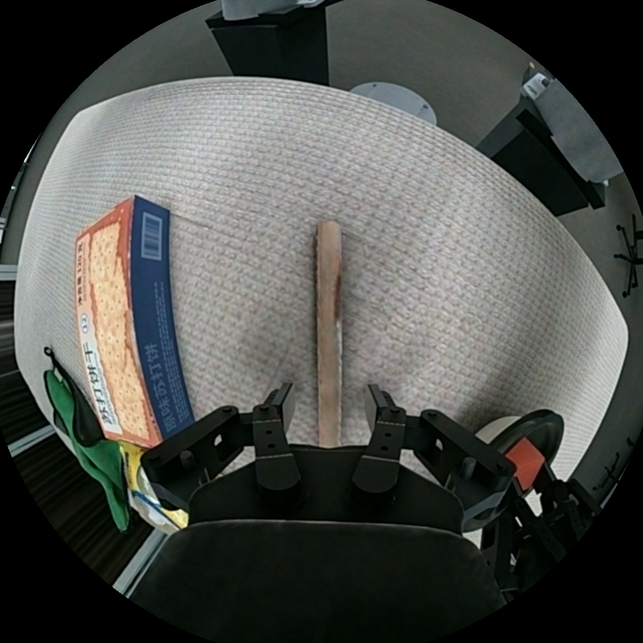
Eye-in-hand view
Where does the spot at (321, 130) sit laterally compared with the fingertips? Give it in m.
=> left: 0.007
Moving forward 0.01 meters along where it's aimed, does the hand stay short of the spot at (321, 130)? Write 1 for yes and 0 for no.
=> 1
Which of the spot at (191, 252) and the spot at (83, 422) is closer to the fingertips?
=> spot at (191, 252)
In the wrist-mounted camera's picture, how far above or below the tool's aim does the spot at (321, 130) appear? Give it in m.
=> up: 0.209
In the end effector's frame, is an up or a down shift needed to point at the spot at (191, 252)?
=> up
